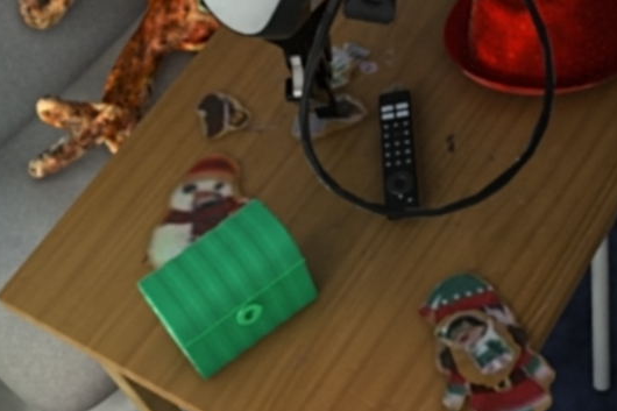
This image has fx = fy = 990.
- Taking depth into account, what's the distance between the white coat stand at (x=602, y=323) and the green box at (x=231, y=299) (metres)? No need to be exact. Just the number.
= 1.08
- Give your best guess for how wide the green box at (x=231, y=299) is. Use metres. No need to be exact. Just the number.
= 0.13
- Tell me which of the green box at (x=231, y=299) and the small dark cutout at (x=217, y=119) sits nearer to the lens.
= green box
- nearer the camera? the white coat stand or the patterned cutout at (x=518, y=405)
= patterned cutout
